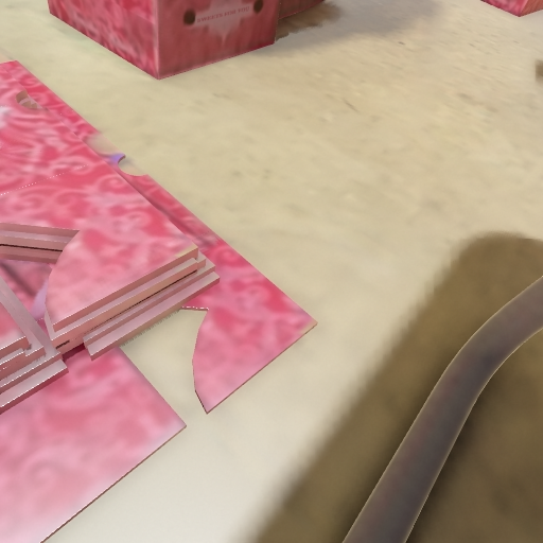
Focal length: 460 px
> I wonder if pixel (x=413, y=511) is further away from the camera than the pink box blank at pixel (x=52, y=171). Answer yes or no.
No
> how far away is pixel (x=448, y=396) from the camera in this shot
18.8 cm
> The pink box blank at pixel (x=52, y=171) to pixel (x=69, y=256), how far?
5.9 cm
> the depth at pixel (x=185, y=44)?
34.9 cm
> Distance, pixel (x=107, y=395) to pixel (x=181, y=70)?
27.7 cm
